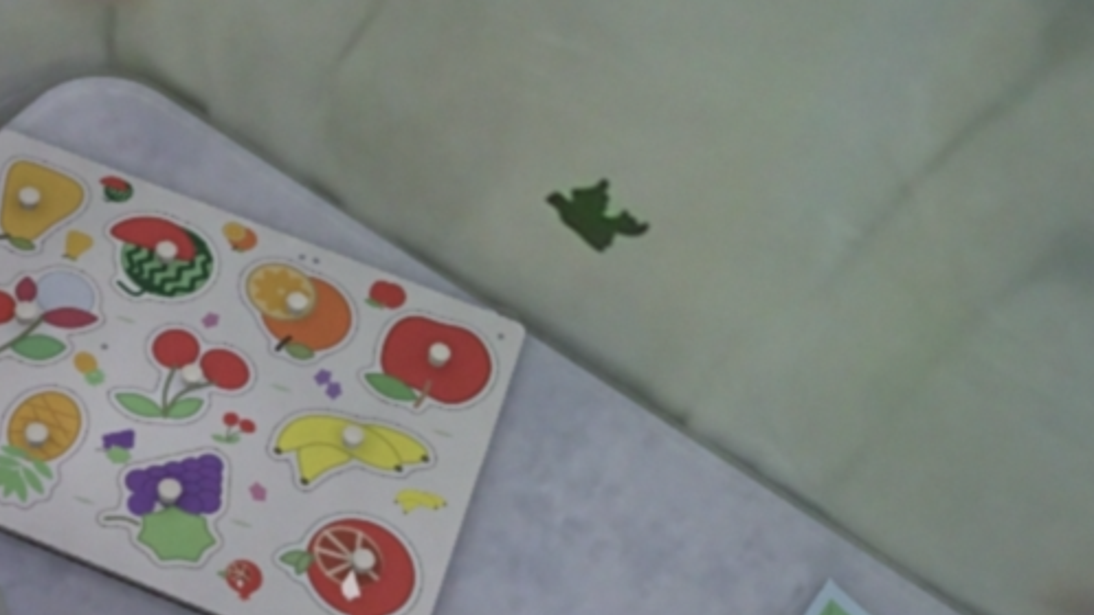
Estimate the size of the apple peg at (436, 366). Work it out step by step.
Actual size ≈ 6.3 cm
Edge pixels: (376, 344), (491, 386)
Apparent size = √((491 − 376)² + (386 − 344)²) = 122 px
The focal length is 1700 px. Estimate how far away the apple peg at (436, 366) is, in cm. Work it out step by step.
Distance = focal length × actual size / apparent size = 1700 × 6.3 / 122 = 87.8 cm
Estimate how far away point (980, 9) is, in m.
0.67
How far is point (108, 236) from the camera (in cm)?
88.3
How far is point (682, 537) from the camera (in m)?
0.85
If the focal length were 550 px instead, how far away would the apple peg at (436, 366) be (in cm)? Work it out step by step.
Distance = focal length × actual size / apparent size = 550 × 6.3 / 122 = 28.4 cm
